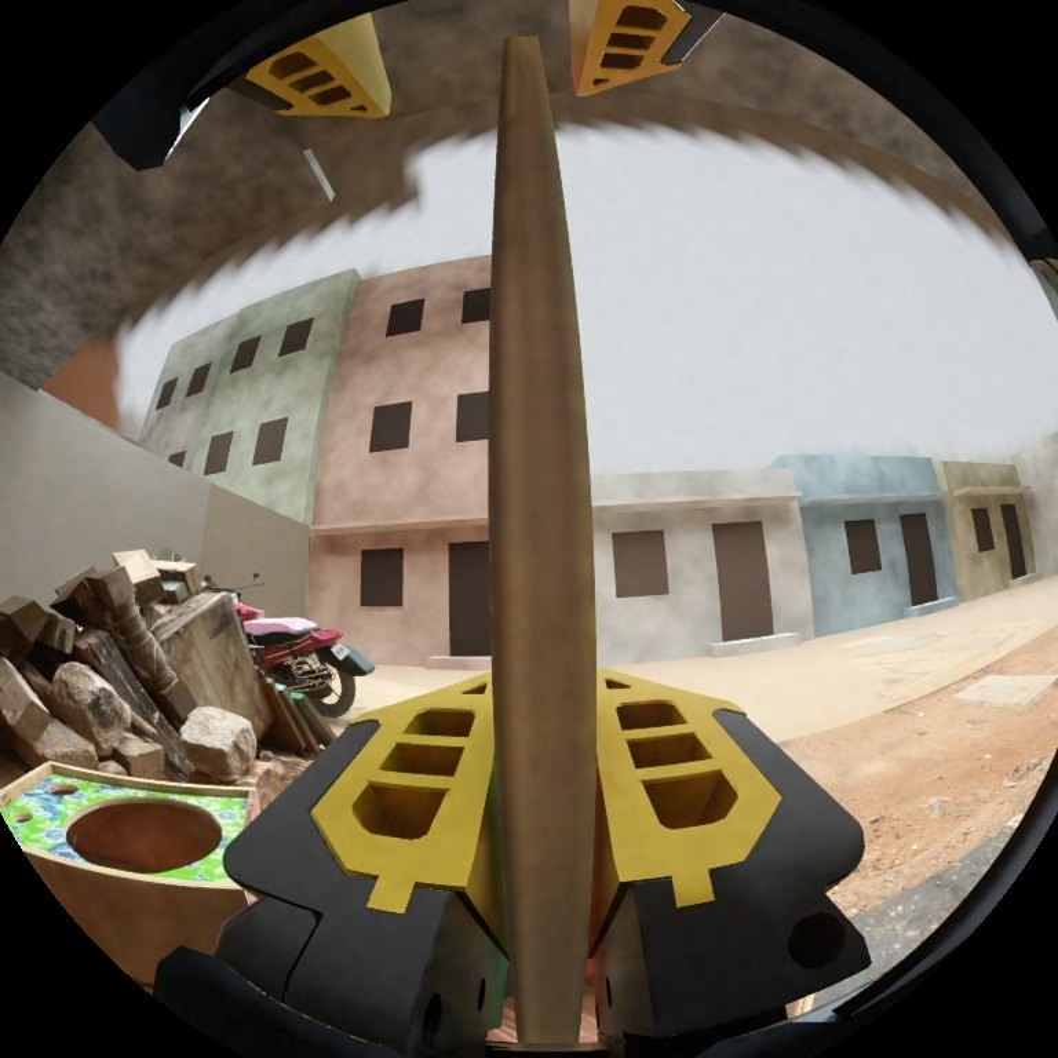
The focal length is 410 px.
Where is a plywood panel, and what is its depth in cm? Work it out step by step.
Pixel: (532, 398)
Endpoints: (489, 541), (593, 538)
Size in the image = sqrt((593 - 489)**2 + (541 - 538)**2) = 104 px
Actual size ~ 1.2 cm
Depth = focal length * actual size / size in the image = 410 * 1.2 / 104 = 4.7 cm
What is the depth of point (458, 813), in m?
0.039
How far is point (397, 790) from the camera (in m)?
0.044
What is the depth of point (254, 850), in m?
0.027
